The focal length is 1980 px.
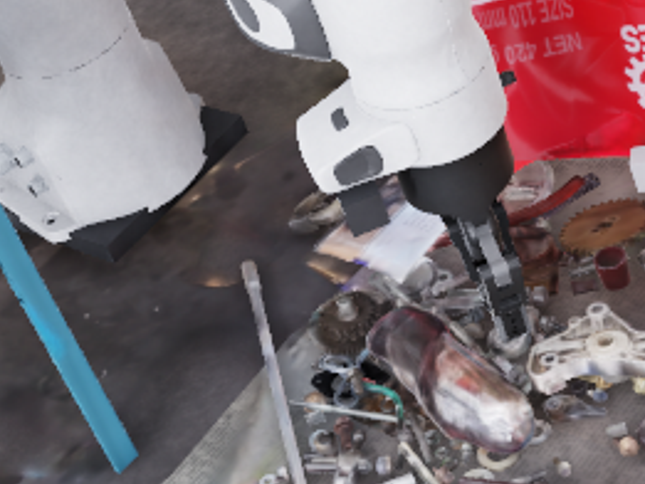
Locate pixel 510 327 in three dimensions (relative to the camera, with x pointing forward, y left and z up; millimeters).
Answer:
(1318, -124, -56)

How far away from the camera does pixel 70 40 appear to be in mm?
1503

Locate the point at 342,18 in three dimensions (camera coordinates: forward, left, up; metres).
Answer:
(1.157, -0.012, 0.131)

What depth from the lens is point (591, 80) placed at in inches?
55.62

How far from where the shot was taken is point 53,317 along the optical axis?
4.303 ft

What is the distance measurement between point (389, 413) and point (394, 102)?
0.259 meters

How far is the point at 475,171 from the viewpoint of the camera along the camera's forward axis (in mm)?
1228

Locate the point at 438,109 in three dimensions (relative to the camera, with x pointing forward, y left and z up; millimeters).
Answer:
(1186, -70, 79)

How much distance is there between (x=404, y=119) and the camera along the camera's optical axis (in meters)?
1.192

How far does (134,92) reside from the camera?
5.102 feet

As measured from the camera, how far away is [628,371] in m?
1.277

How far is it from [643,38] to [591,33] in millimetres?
36

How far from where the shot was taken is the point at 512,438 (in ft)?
4.164

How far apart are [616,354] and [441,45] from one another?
0.816 feet

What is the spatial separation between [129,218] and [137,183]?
1.12 inches

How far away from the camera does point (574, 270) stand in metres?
1.394

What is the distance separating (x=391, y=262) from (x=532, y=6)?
0.695 feet
